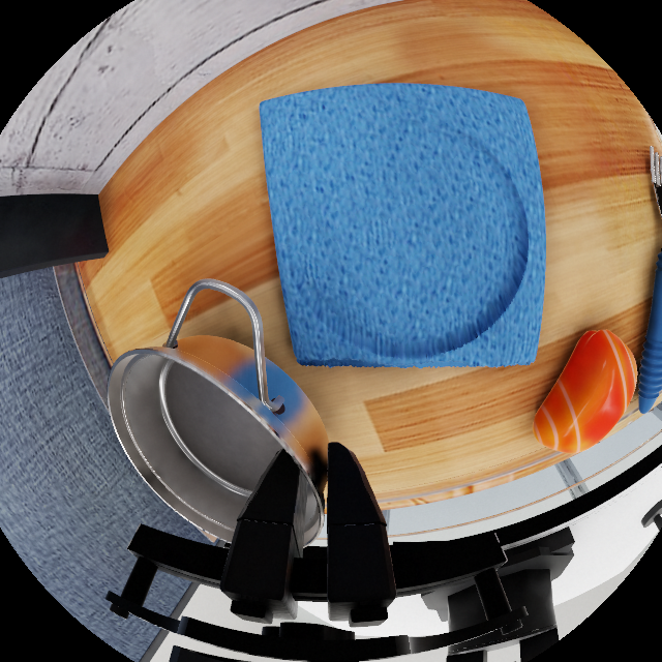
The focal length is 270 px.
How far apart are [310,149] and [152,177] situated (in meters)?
0.097

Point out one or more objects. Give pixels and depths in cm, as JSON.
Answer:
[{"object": "blue cloth", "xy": [430, 193], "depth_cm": 8.0}, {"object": "silver metal pot", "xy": [170, 422], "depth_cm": 11.7}]

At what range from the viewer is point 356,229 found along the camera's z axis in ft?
0.293

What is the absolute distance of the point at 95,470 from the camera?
11.3 centimetres

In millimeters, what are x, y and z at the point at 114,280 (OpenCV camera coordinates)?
(-145, -34, 134)

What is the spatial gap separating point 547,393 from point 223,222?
0.170 m

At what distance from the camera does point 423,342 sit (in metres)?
0.099

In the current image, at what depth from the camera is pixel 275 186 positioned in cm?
8.9

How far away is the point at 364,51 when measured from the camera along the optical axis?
0.068 m

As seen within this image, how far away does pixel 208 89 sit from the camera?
3.38 inches

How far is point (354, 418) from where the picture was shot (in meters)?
0.119

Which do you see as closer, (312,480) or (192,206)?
(312,480)

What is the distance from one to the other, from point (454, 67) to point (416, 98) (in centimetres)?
3.3

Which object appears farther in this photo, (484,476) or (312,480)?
(484,476)

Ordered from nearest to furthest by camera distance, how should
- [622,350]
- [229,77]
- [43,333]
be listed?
1. [622,350]
2. [229,77]
3. [43,333]

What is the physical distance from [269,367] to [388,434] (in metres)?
0.069

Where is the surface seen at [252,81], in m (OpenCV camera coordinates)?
(-0.037, -0.118, 0.082)

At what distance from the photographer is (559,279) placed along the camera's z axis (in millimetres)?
80
